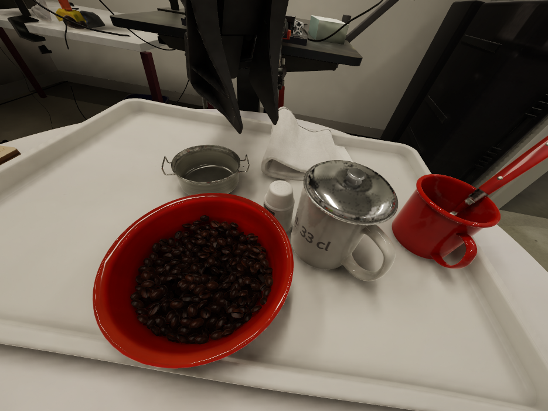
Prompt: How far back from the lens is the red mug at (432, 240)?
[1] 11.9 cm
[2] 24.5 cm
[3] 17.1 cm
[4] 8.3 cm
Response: [2] 24.5 cm

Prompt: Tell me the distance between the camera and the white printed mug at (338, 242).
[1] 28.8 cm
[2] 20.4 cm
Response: [2] 20.4 cm

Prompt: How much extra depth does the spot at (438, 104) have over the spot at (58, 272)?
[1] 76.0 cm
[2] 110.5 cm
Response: [2] 110.5 cm

